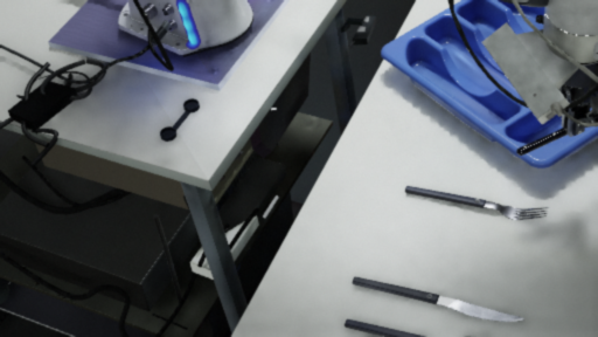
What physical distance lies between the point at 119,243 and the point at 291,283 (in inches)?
24.95

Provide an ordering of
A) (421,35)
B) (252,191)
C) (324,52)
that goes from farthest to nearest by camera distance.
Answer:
(324,52), (252,191), (421,35)

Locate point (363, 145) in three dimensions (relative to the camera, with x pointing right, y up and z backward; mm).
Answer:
(95, 33, -1477)

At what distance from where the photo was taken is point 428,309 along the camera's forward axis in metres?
1.261

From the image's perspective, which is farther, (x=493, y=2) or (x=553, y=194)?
(x=493, y=2)

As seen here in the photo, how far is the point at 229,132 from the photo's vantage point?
1493 mm

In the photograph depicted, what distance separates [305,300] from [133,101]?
467mm

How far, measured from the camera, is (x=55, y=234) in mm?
1892

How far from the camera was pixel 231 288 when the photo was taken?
168.8 cm

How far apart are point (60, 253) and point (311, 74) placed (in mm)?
1079

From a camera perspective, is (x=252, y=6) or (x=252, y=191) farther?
(x=252, y=191)

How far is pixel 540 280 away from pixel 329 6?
0.637m

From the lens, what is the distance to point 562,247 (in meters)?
1.304

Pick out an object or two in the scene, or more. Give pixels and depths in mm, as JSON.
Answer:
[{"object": "black handled knife", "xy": [487, 315], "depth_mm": 1240}, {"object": "black handled fork", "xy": [503, 210], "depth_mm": 1354}]

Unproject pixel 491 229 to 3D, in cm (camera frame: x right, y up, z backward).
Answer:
(25.5, -8.1, -133.8)

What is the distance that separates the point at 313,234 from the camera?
1.368m

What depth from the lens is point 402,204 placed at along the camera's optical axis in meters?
1.388

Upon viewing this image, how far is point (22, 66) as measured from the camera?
165.6 cm
